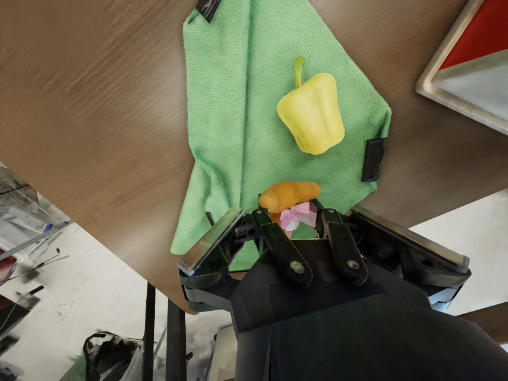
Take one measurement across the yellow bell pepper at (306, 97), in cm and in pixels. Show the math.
Actual size ≈ 7.7 cm
Edge pixels: (299, 56), (316, 154)
Size in pixels = sqrt((316 - 299)^2 + (154 - 56)^2) = 99 px
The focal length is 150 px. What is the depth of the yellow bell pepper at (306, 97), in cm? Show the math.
Depth = focal length * actual size / size in pixels = 150 * 7.7 / 99 = 11.7 cm
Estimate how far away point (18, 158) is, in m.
0.182
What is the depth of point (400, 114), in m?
0.159
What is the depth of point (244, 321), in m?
0.057
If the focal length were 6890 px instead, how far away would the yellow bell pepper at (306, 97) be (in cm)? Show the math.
Depth = focal length * actual size / size in pixels = 6890 * 7.7 / 99 = 535.9 cm
